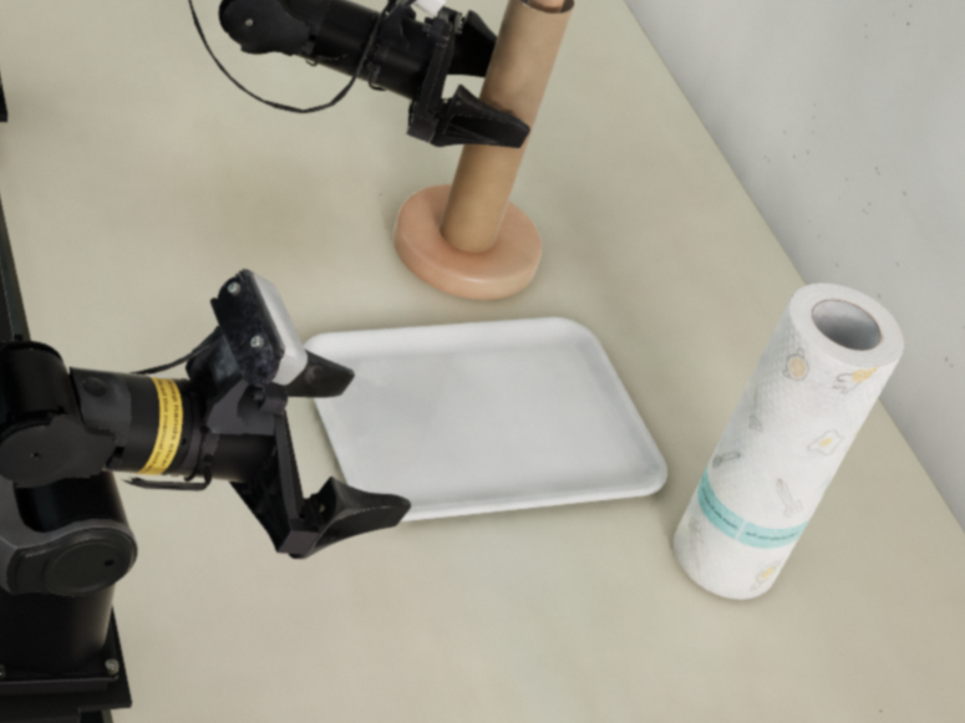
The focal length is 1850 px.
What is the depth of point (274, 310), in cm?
105.5
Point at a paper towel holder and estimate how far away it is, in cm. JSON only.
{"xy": [452, 278], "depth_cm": 154.9}
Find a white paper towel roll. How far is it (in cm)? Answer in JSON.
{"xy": [817, 341], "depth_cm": 121.4}
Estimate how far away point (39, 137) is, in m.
1.61
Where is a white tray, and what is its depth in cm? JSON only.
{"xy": [524, 428], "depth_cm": 145.0}
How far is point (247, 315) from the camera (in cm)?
105.0
